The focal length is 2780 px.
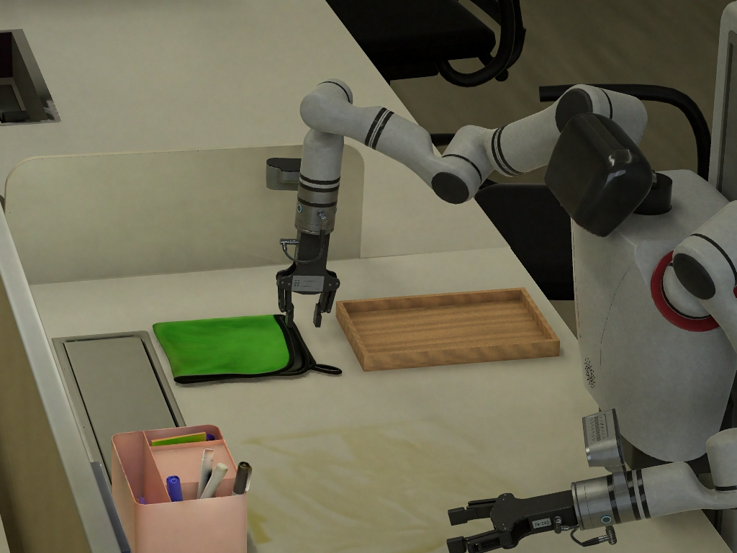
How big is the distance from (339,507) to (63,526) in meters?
0.520

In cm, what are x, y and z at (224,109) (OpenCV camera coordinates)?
(-25.5, -29.6, 493.6)

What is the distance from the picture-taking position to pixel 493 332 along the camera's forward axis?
4071 mm

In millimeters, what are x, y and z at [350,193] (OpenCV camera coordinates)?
(-27, -128, 4277)

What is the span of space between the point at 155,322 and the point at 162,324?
0.031m

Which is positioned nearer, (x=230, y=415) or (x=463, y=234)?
(x=230, y=415)

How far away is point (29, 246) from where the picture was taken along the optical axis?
13.737 ft

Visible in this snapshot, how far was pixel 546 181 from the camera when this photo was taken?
137.69 inches

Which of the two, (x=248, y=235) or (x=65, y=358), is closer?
(x=65, y=358)

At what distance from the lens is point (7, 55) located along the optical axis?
5.304 metres

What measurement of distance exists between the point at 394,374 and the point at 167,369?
0.324m

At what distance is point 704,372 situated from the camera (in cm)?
341.1

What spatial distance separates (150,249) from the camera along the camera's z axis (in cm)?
423.7

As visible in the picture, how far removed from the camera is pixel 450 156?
3834 mm

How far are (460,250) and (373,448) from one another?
715 mm

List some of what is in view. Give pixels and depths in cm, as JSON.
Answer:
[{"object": "wooden tray wall", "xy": [451, 300], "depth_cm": 415.1}, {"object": "flat rectangular panel", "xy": [87, 423], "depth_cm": 379.0}, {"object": "green cloth", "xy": [267, 348], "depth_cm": 400.2}]

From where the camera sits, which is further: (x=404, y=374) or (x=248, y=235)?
(x=248, y=235)

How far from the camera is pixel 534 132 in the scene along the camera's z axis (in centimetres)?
371.0
